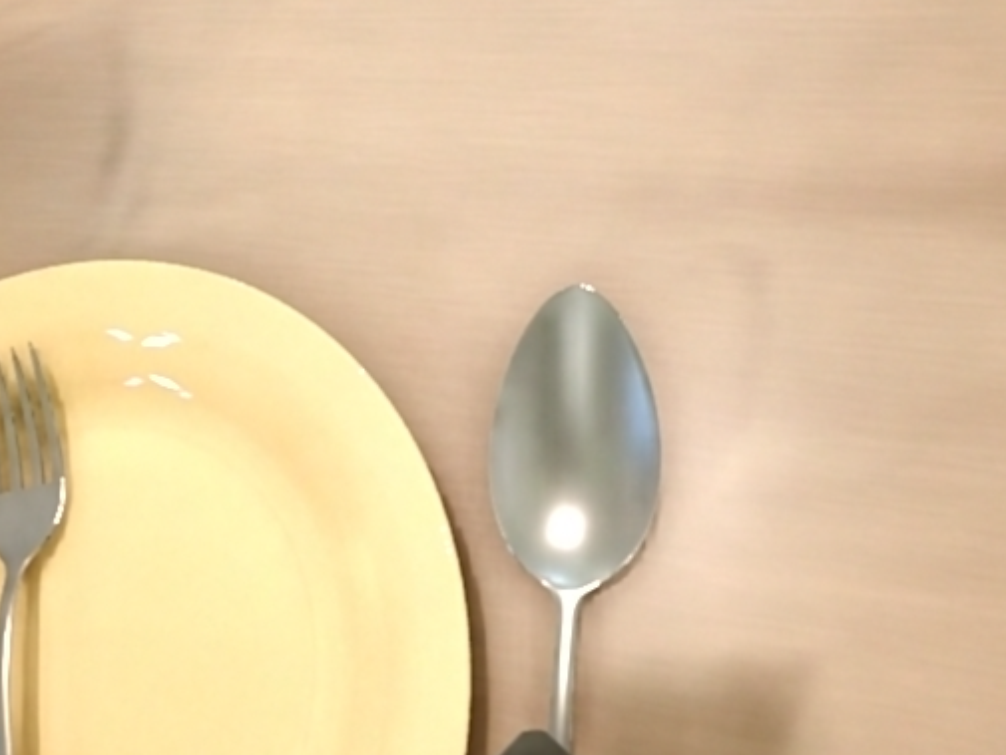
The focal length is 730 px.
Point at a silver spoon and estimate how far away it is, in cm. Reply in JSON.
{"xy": [592, 389], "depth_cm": 17.8}
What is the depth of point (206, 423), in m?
0.202
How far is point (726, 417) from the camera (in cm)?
18.2
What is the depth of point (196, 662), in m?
0.185
